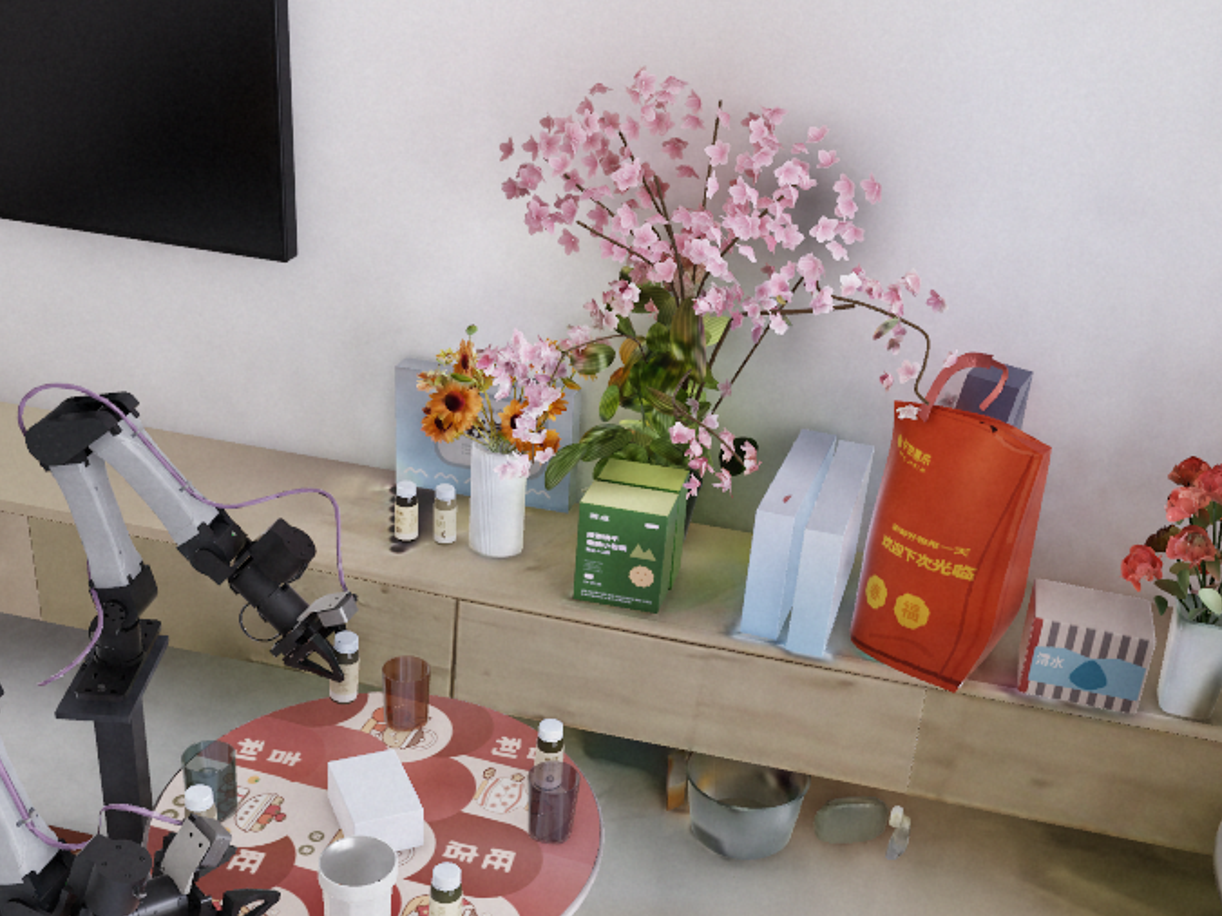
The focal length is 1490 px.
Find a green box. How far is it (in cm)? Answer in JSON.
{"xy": [638, 578], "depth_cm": 245.5}
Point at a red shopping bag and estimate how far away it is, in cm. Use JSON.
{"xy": [945, 515], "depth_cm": 229.3}
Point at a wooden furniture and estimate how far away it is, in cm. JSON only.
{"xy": [723, 706], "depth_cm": 250.7}
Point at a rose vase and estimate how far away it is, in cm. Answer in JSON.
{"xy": [1202, 665], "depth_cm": 228.3}
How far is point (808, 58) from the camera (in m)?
2.375
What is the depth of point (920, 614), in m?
2.356
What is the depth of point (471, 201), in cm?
260.2
